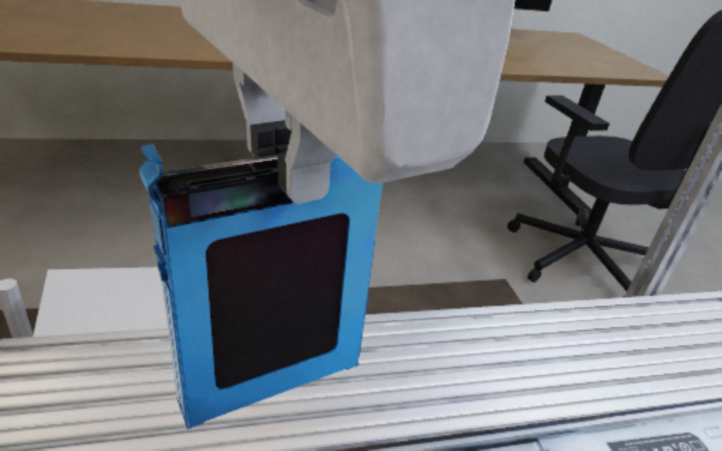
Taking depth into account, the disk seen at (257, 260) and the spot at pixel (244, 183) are 43 millimeters apart.
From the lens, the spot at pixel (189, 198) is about 213 millimeters away.
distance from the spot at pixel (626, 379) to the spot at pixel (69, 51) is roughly 1742 millimeters
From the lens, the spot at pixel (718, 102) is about 1655 millimeters away.
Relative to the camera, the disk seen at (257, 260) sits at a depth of 249 millimeters.
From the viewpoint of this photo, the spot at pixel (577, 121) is 1792 millimeters away.
